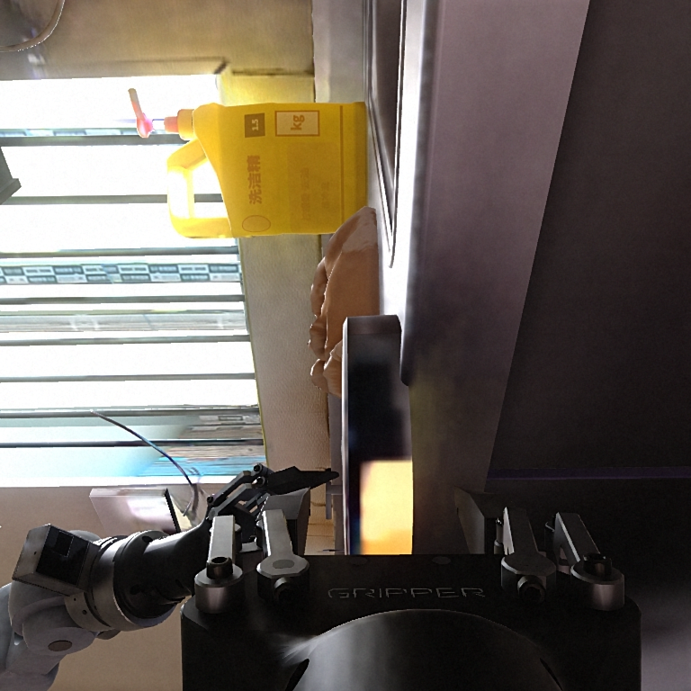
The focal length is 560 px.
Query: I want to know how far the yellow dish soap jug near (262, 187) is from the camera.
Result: 0.62 meters
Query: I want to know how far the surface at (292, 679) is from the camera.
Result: 0.09 meters
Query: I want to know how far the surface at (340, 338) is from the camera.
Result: 0.46 meters
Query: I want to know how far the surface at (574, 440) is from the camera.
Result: 0.29 meters
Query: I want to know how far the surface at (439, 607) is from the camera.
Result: 0.11 meters
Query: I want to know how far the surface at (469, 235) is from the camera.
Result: 0.20 meters
